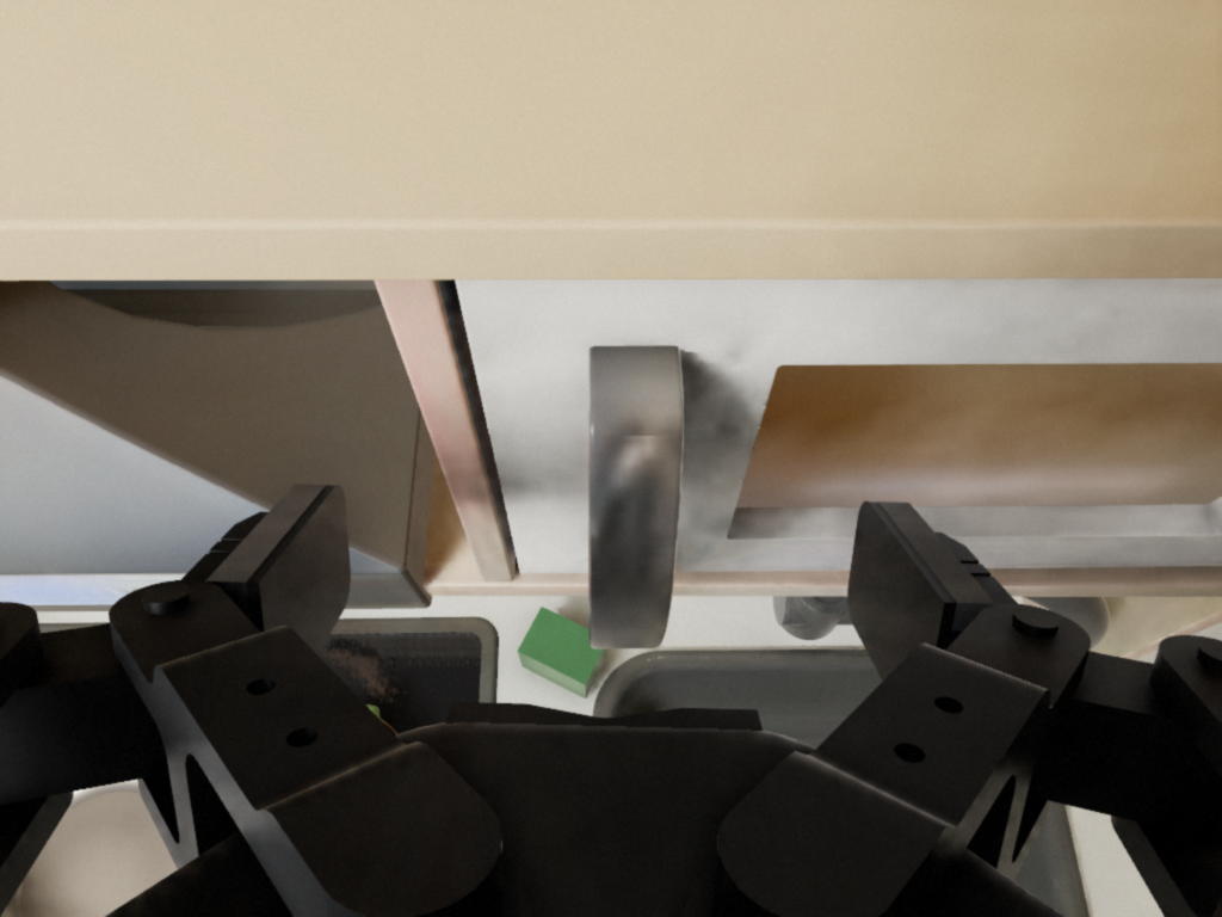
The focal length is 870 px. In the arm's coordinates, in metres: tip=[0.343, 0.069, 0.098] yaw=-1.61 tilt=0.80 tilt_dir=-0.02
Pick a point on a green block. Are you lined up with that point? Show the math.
Green block: pixel (557, 653)
Where the gripper would land if lowered vertically: (600, 587)
Error right in the picture ≈ -0.021 m
Error up in the picture ≈ 0.050 m (measured parallel to the ground, though from here the point appears below the landing spot)
Picture right, in the arm's axes = (cos(yaw), sin(yaw)) = (cos(-1.61), sin(-1.61)) = (-0.039, -0.999)
Picture up, in the arm's axes = (-sin(yaw), cos(yaw)) = (0.999, -0.039)
Move = error right × picture right + error up × picture up = -0.021 × (-0.039, -0.999) + 0.050 × (0.999, -0.039) = (0.051, 0.019) m
Goal = tip + move = (0.343, 0.069) + (0.051, 0.019) = (0.394, 0.088) m
Length of the move = √(0.051² + 0.019²) = 0.054 m
Lined up (within 0.02 m)? 0.054 ≥ 0.02, so no
